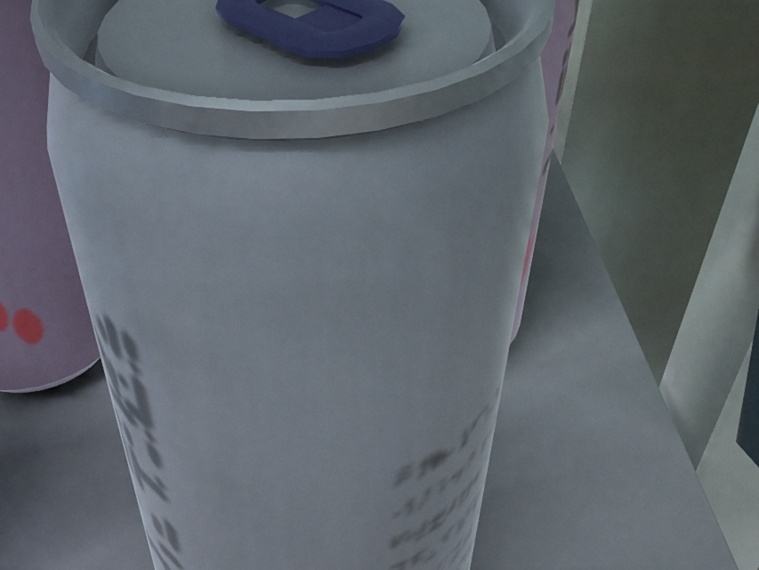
In the photo, the surface at [13, 8] is found to the left of the gripper.
Horizontally, the surface at [214, 569] is offset from the gripper to the left.
The surface at [162, 222] is positioned to the gripper's left.
The surface at [13, 8] lies ahead of the gripper tips, along the gripper axis, by 11 centimetres.
The gripper, to aim squarely at the surface at [13, 8], must move in the image up.
The distance from the camera to the surface at [214, 569] is 11 centimetres.
